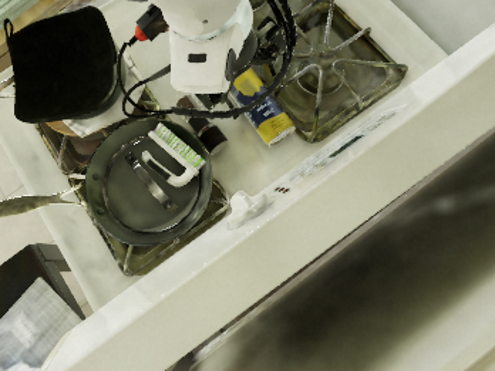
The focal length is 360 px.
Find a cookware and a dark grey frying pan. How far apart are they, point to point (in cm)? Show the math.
Cookware: pixel (132, 201), depth ≈ 59.1 cm
Dark grey frying pan: pixel (93, 191), depth ≈ 59.6 cm
Gap in the image plane ≈ 6.8 cm
Depth gap = 59.6 − 59.1 = 0.5 cm
Distance = √(gap in the image plane² + depth gap²) = √(6.8² + 0.5²) = 6.8 cm
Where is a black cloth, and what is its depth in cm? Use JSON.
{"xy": [70, 49], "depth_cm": 59.1}
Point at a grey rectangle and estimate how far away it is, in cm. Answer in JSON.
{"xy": [43, 331], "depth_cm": 77.6}
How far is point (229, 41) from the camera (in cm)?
37.2
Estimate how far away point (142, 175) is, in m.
0.56
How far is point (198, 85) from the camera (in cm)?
38.8
